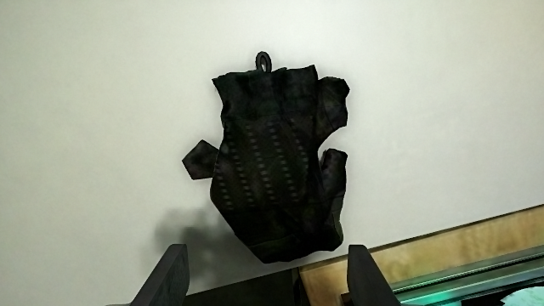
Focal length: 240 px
From the viewpoint of this photo, pixel <348, 240> is 23.7 cm away.
The estimated depth of the black glove at <261, 148> from the camera is 19.0 cm.
The straight-line distance between the black glove at <261, 148> and pixel <235, 143> is 2.1 cm.
Of pixel <341, 302> and pixel <230, 181>, nearest the camera position is pixel <230, 181>.
From where the picture was taken, pixel <18, 267> is about 24.3 cm away.
From the viewpoint of this photo, pixel <235, 143> is 18.9 cm away.
Pixel <335, 155> sits 19.6 cm from the camera.
